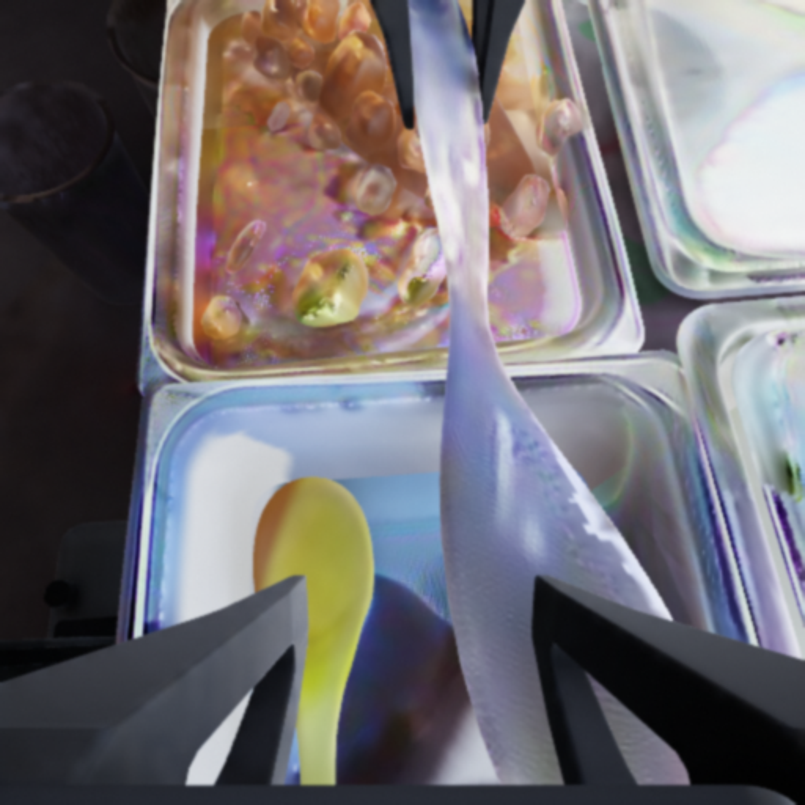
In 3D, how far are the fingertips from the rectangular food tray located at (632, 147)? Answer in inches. Around 12.3 inches, I'd say.
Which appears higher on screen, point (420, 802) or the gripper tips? The gripper tips are higher in the picture.
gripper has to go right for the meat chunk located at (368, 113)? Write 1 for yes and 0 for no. 0
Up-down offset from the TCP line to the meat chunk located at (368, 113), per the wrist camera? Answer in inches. Move 5.9 inches up.
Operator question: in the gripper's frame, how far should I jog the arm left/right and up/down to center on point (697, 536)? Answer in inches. Shift 5.0 inches right and 2.1 inches down.
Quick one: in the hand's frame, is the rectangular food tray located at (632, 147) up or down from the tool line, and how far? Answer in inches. Move 5.0 inches up.
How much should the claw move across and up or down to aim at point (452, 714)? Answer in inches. Correction is 0.8 inches right and 6.0 inches down.
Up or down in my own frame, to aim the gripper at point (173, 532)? It's down in the gripper's frame.
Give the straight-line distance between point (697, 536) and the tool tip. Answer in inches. It's 7.6 inches.
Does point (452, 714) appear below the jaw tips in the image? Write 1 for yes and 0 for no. 1.
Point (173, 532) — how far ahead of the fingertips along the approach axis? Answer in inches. I'd say 5.6 inches.
